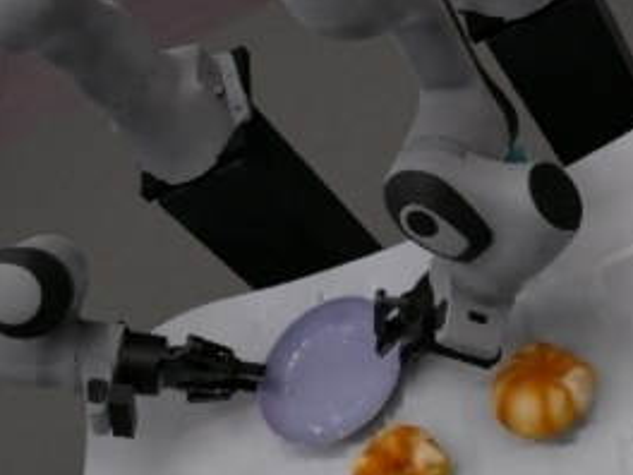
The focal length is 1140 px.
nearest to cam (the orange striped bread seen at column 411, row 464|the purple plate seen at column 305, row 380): The orange striped bread
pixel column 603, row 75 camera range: 145.0cm
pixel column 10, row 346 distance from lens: 134.8cm
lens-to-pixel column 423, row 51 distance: 106.3cm
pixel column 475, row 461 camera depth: 118.8cm
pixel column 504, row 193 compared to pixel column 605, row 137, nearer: Pixel column 504, row 193
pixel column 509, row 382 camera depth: 116.0cm
